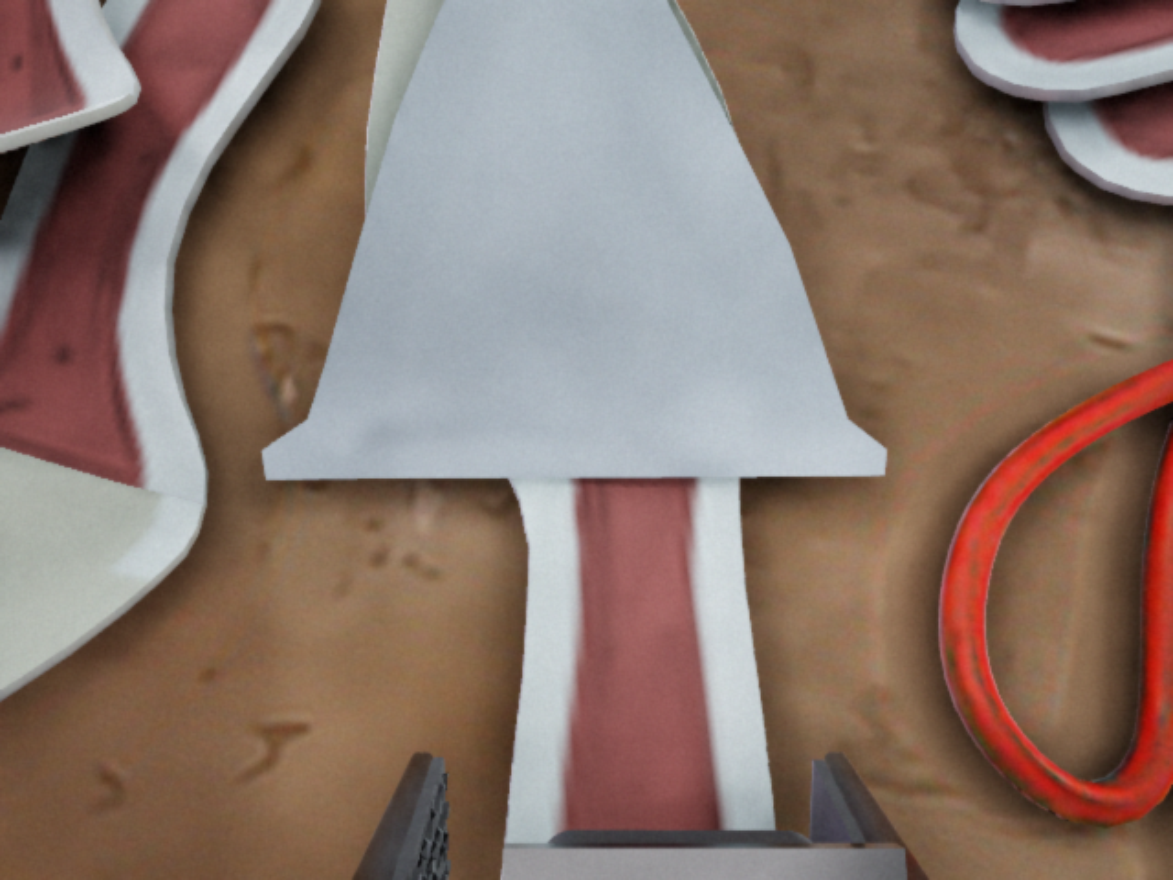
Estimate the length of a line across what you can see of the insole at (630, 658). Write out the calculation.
Physical size ≈ 4.7 cm
Opposite edges: (524, 661), (754, 655)
Apparent size = √((754 - 524)² + (661 - 655)²) = 230 px
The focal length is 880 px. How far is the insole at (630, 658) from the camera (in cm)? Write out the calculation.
Depth = focal length · physical size / apparent size = 880 · 4.7 / 230 = 18.0 cm
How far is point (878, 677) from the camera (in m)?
0.194
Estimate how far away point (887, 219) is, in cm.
22.3
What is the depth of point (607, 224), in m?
0.182
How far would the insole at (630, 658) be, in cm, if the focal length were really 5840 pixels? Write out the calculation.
Depth = focal length · physical size / apparent size = 5840 · 4.7 / 230 = 119.3 cm
